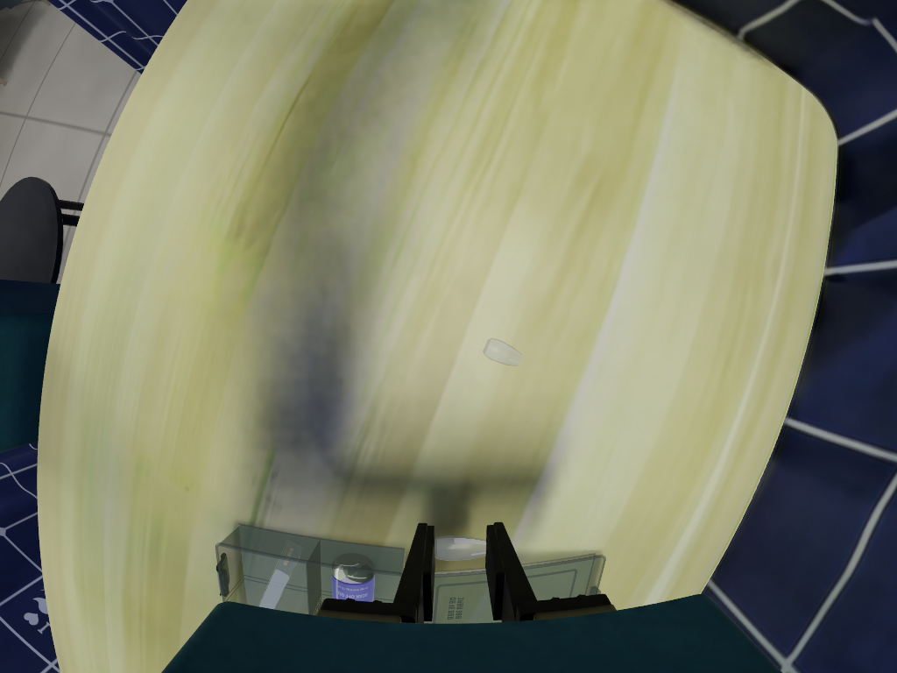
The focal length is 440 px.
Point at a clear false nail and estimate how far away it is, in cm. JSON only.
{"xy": [512, 354], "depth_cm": 26.6}
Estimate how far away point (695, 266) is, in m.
0.267
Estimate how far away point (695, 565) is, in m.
0.276
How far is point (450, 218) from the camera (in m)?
0.265
